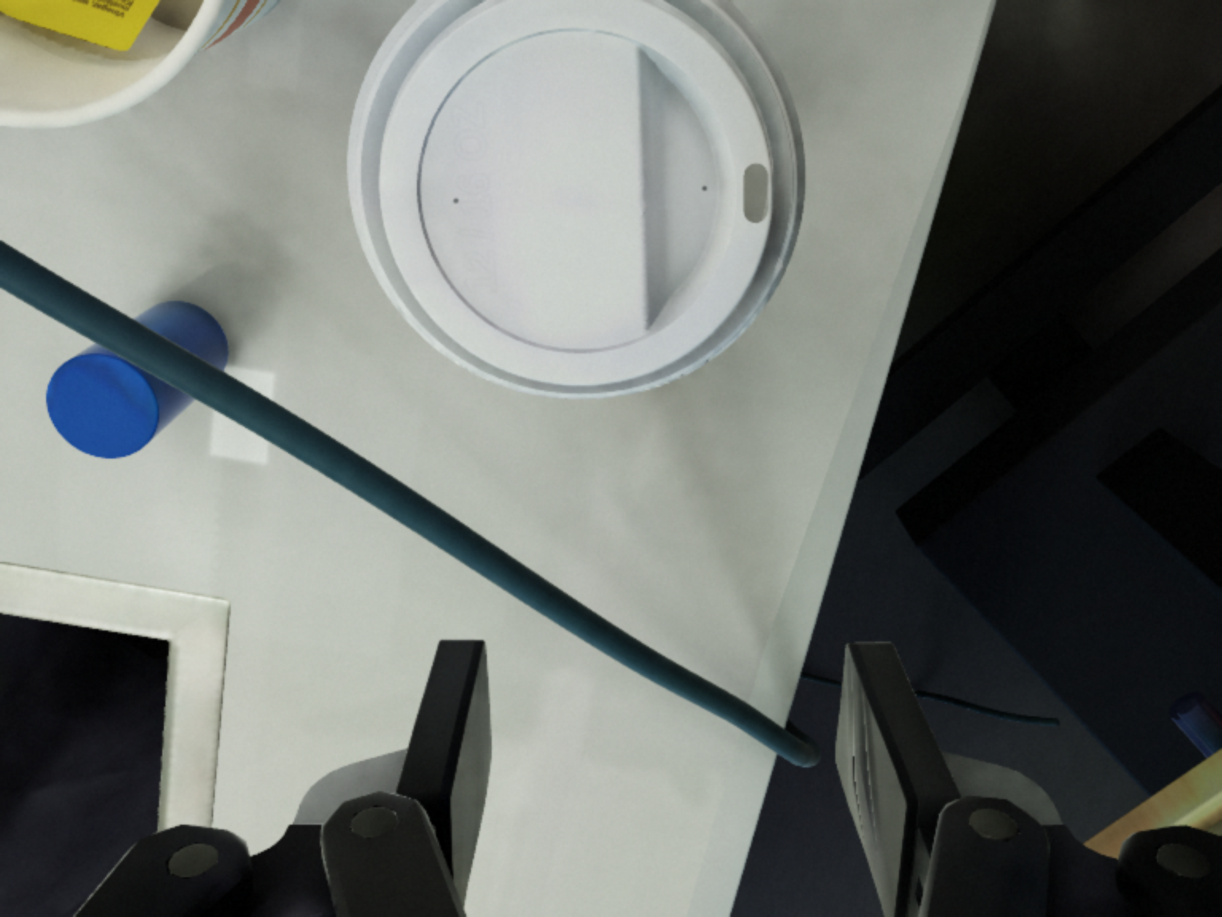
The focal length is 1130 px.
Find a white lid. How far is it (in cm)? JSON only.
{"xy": [629, 155], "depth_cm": 21.5}
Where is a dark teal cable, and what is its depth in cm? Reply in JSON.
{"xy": [131, 341], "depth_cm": 24.2}
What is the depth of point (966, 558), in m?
1.180
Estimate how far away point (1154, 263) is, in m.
1.256
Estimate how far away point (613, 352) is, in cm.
22.8
